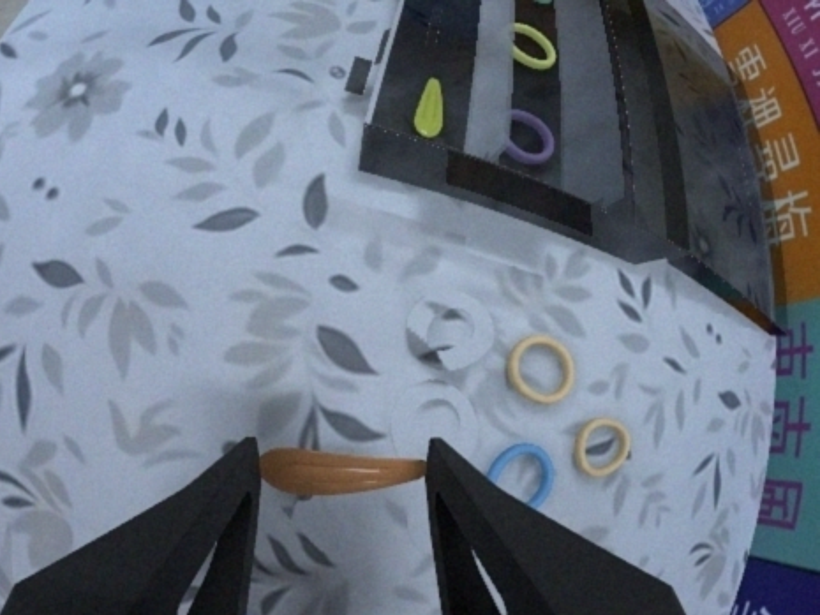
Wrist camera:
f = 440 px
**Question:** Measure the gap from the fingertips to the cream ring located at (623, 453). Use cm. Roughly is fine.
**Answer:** around 19 cm

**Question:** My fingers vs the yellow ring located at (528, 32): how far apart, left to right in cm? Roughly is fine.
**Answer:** 13 cm to the right

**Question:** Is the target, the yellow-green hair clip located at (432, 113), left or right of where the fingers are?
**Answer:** right

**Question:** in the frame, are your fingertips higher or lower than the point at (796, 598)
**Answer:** higher

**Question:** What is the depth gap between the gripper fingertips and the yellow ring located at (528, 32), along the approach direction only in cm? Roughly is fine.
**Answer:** around 23 cm

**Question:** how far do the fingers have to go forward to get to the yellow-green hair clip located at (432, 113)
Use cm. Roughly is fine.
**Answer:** around 17 cm

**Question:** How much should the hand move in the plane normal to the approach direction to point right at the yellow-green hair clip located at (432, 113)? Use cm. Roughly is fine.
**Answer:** 5 cm to the right and 9 cm up

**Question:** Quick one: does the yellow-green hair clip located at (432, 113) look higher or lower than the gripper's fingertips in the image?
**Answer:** higher

